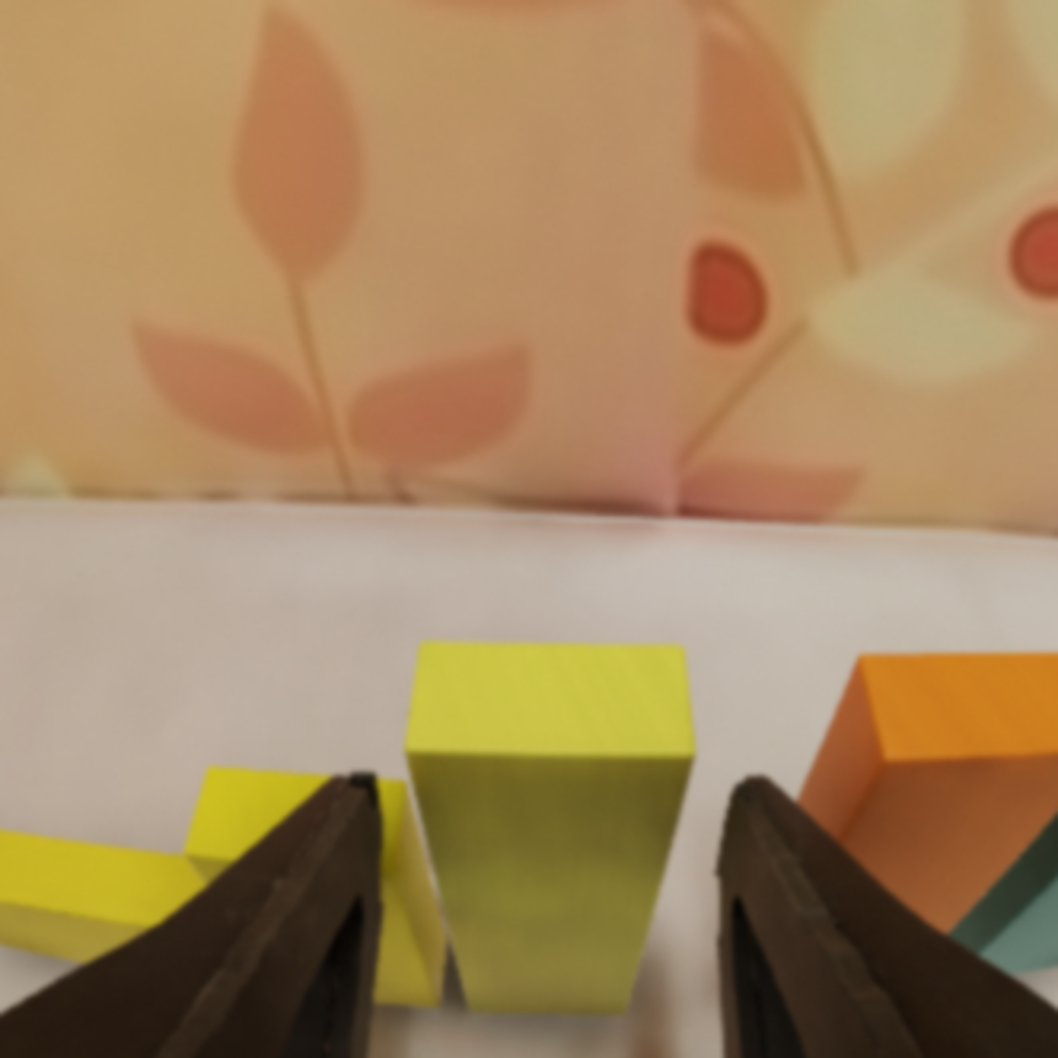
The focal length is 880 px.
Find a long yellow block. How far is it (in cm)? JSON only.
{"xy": [495, 737], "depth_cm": 8.4}
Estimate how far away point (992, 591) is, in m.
0.22
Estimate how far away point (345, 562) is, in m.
0.23
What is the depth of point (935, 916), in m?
0.11
